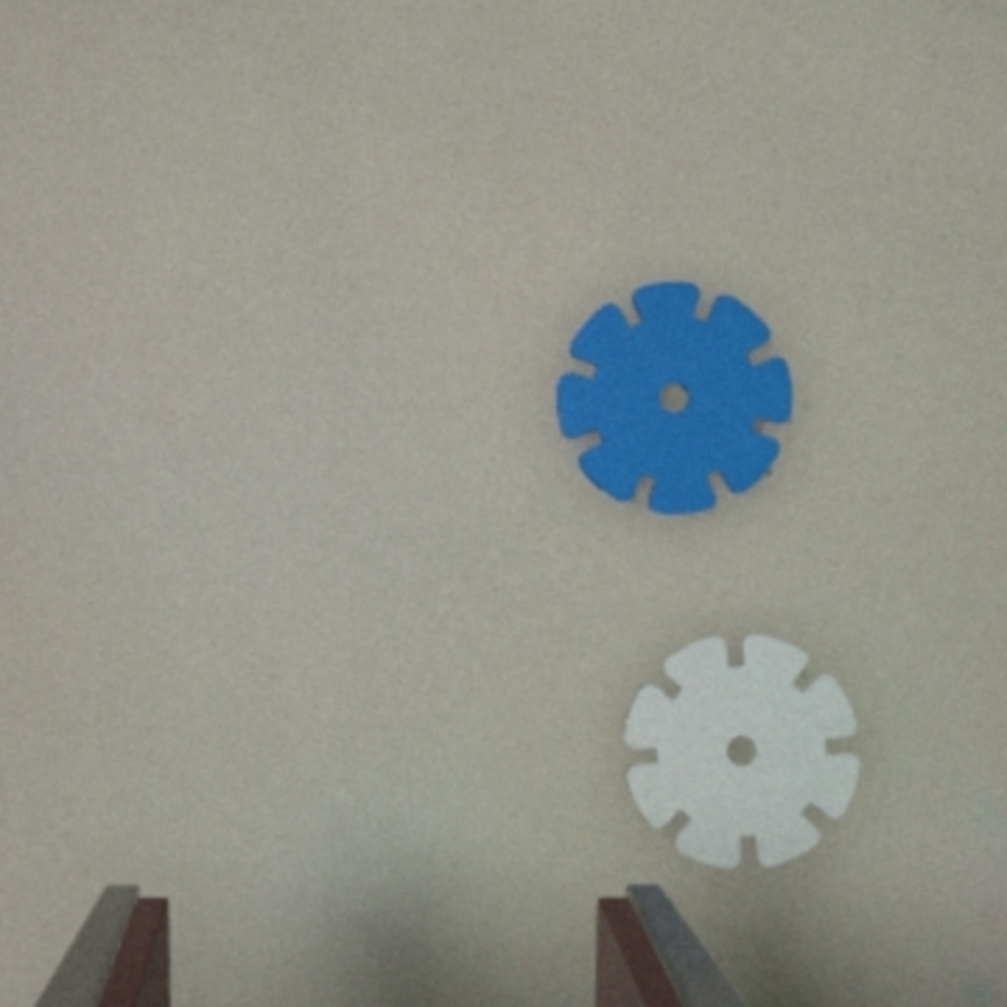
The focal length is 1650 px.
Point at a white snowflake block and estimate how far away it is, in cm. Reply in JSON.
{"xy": [820, 711], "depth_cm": 23.3}
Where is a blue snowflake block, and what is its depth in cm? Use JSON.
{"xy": [647, 432], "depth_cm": 23.6}
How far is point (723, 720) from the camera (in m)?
0.234
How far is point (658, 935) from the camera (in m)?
0.150
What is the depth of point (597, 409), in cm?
23.6
